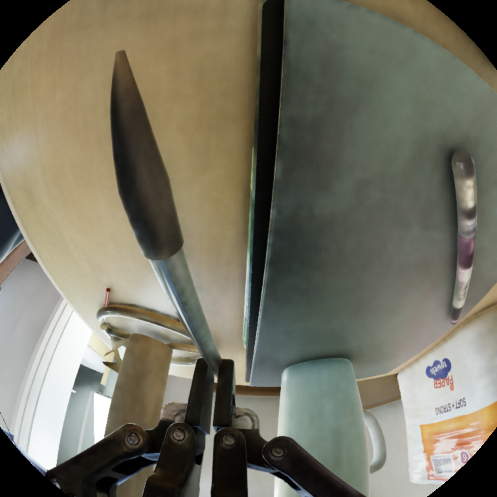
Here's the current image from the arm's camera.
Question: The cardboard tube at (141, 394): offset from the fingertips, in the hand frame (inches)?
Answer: Left 3.0 in; down 2.8 in; forward 0.2 in

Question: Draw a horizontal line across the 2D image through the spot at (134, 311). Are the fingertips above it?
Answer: No

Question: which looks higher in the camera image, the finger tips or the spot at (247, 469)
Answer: The finger tips

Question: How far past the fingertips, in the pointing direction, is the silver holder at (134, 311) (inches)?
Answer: ~1.9 in

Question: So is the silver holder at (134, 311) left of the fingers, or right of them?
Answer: Left

